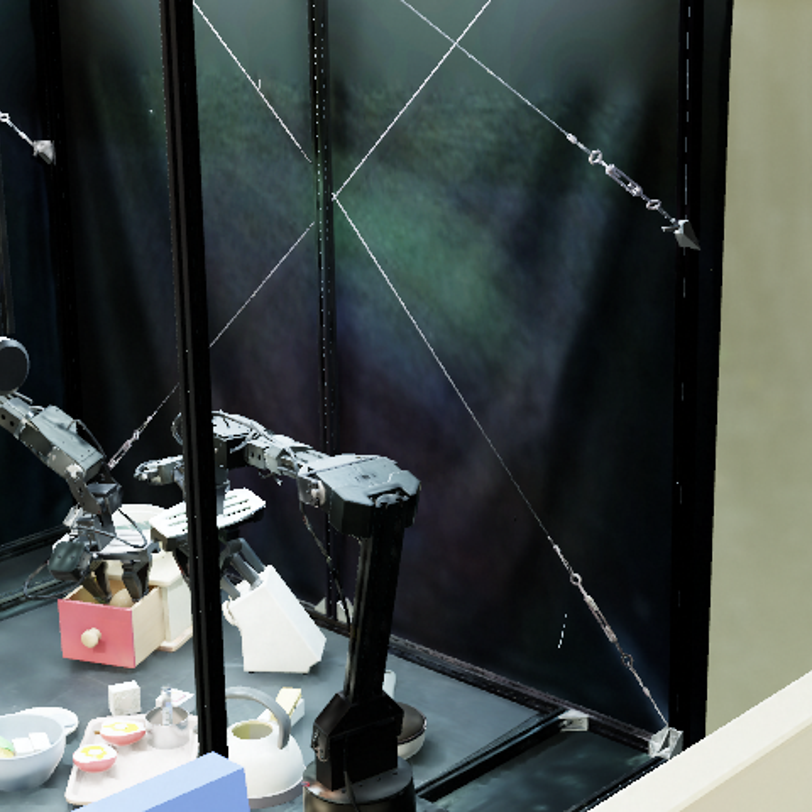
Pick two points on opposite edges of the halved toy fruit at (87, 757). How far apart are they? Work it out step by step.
Actual size ~ 5.4 cm
Edge pixels: (72, 757), (116, 757)
Size in pixels = 116 - 72 = 44 px
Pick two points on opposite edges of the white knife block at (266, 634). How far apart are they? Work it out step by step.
Actual size ~ 10.3 cm
Edge pixels: (243, 651), (302, 608)
Size in pixels = sqrt((302 - 243)**2 + (651 - 608)**2) = 73 px
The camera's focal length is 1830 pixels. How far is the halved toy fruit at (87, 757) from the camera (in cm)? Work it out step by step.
Distance = focal length * actual size / size in pixels = 1830 * 5.4 / 44 = 224.6 cm
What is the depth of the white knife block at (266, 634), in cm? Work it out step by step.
Distance = focal length * actual size / size in pixels = 1830 * 10.3 / 73 = 258.2 cm
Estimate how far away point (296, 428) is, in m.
2.658
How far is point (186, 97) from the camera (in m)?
1.502
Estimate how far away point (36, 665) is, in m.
2.583
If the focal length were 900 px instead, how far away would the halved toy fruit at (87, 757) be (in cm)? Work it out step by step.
Distance = focal length * actual size / size in pixels = 900 * 5.4 / 44 = 110.5 cm
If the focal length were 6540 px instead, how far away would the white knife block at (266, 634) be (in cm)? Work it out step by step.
Distance = focal length * actual size / size in pixels = 6540 * 10.3 / 73 = 922.8 cm
